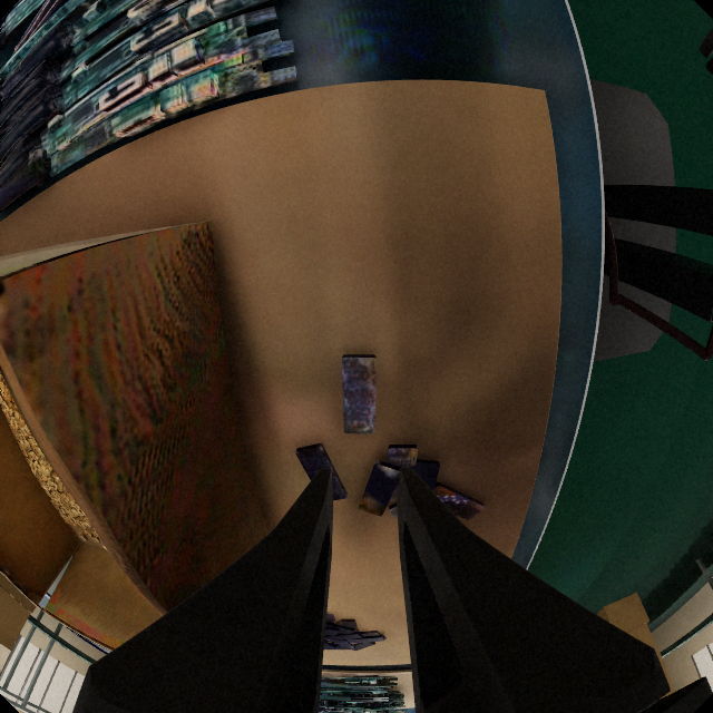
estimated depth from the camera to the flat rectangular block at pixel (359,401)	10.4 centimetres
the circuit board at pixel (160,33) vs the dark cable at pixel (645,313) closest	the circuit board
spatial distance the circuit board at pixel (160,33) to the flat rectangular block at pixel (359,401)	13.1 centimetres
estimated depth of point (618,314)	57.7 centimetres
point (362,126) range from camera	7.3 centimetres
